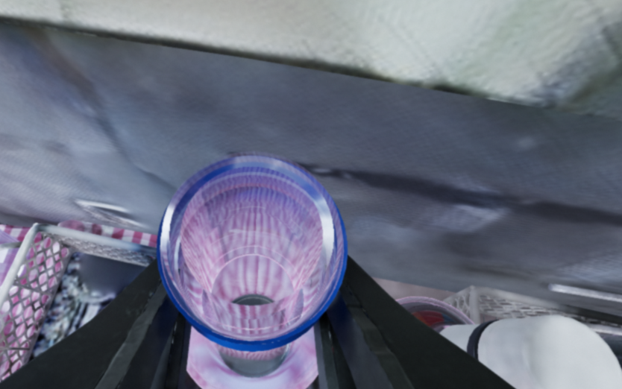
> How far into the scene is the white wire crate located at (x=84, y=267), counting from the camera? Roughly is fine.
39cm
> Okay, how far behind the spot at pixel (x=159, y=340) does the spot at pixel (x=581, y=337) sit? Roughly is fine.
9cm
> What's nearer the camera in this picture, the spot at pixel (x=40, y=346) or the spot at pixel (x=594, y=348)?
The spot at pixel (x=594, y=348)
> How far does the spot at pixel (x=461, y=296) lie from the point of view of this shot? Roughly is fine.
40cm
> what depth is the spot at pixel (x=526, y=339) at
Roughly is fine.
15cm
> Depth estimate for the spot at pixel (x=402, y=327), please. Roughly is fine.
6cm
> How far does the white wire crate located at (x=84, y=267) sit from the spot at pixel (x=581, y=337)? Roughly is fine.
42cm
